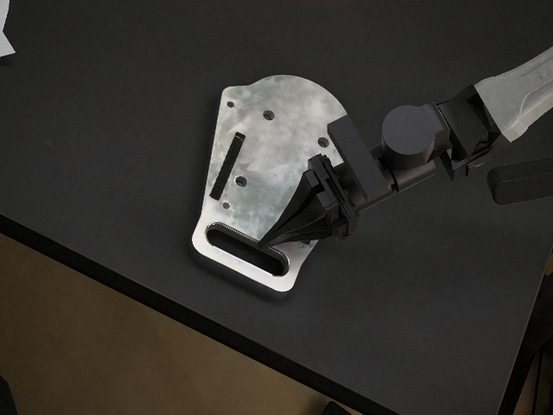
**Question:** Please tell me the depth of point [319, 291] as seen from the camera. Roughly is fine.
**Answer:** 10 ft

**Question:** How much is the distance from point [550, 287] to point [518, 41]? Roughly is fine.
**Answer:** 2 ft

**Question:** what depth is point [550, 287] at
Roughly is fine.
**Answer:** 12 ft

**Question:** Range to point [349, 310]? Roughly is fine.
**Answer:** 10 ft

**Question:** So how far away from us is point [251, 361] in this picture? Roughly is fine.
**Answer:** 12 ft

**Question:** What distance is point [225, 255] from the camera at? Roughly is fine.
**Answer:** 9 ft

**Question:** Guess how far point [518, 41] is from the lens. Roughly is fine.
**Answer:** 11 ft

